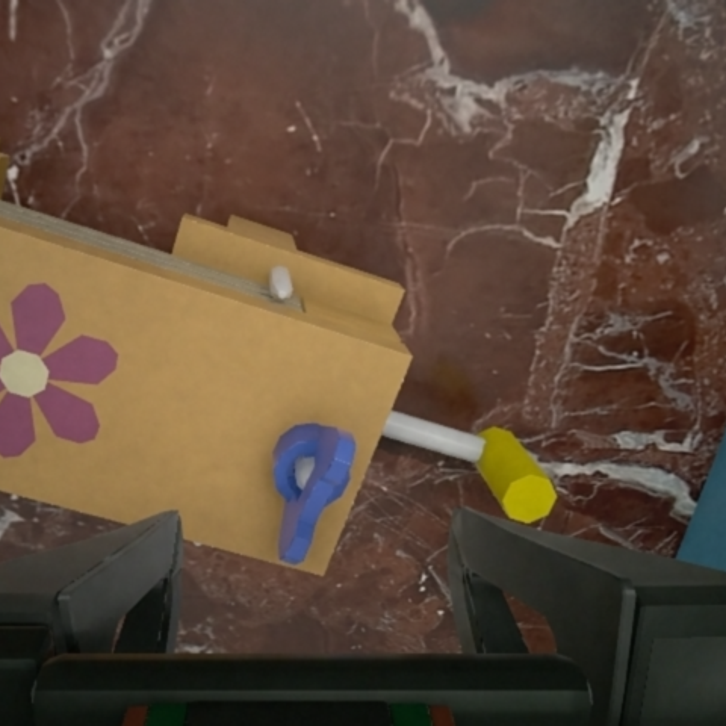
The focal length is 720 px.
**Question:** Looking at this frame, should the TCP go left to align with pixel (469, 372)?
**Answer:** no

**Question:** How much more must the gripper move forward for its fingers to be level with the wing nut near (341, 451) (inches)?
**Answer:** 1.1in

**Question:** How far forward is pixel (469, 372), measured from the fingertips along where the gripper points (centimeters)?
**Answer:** 13.9cm

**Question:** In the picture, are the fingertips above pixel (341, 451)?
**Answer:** no

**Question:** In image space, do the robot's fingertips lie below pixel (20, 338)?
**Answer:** yes

